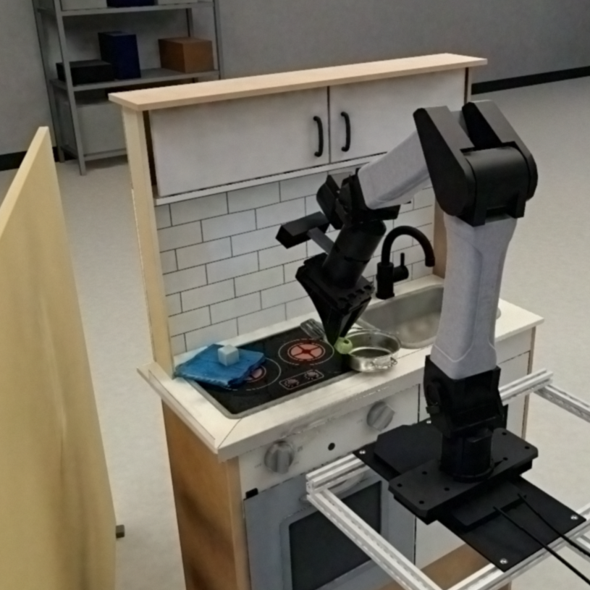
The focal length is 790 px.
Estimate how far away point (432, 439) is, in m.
1.07
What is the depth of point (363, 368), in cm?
123.6
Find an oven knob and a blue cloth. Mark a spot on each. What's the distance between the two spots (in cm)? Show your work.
Oven knob: at (382, 419), depth ≈ 123.6 cm
Blue cloth: at (205, 360), depth ≈ 126.5 cm
Difference across the image ≈ 29.7 cm
Depth difference = 126.5 − 123.6 = 2.9 cm
Straight-line distance = √(difference across the image² + depth difference²) = √(29.7² + 2.9²) = 29.8 cm
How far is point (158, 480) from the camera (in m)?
2.10
